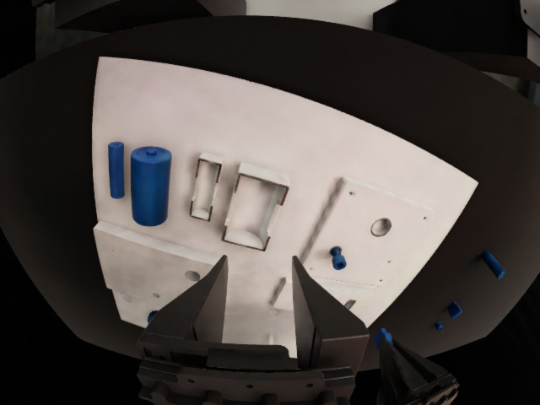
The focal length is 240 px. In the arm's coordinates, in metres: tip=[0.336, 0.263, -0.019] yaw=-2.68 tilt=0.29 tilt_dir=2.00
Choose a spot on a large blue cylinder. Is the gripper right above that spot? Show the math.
Large blue cylinder: at (148, 204)
Where the gripper would land: (262, 215)
Error right in the image ≈ -0.088 m
Error up in the image ≈ 0.027 m
Image right, in the arm's axes = (cos(yaw), sin(yaw)) = (cos(-2.68), sin(-2.68)) = (-0.895, -0.445)
Image up, in the arm's axes = (-sin(yaw), cos(yaw)) = (0.445, -0.895)
Move = error right · image right + error up · image up = -0.088 · (-0.895, -0.445) + 0.027 · (0.445, -0.895) = (0.091, 0.015) m
Goal = tip + move = (0.336, 0.263) + (0.091, 0.015) = (0.427, 0.278) m
Distance to move = √(0.091² + 0.015²) = 0.092 m
Lined up (within 0.02 m)? 0.092 ≥ 0.02, so no
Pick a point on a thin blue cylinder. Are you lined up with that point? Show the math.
Thin blue cylinder: at (115, 164)
Where the gripper would land: (262, 215)
Error right in the image ≈ -0.124 m
Error up in the image ≈ 0.055 m
Image right, in the arm's axes = (cos(yaw), sin(yaw)) = (cos(-2.68), sin(-2.68)) = (-0.895, -0.445)
Image up, in the arm's axes = (-sin(yaw), cos(yaw)) = (0.445, -0.895)
Move = error right · image right + error up · image up = -0.124 · (-0.895, -0.445) + 0.055 · (0.445, -0.895) = (0.135, 0.006) m
Goal = tip + move = (0.336, 0.263) + (0.135, 0.006) = (0.471, 0.269) m
Distance to move = √(0.135² + 0.006²) = 0.135 m
Lined up (within 0.02 m)? 0.135 ≥ 0.02, so no
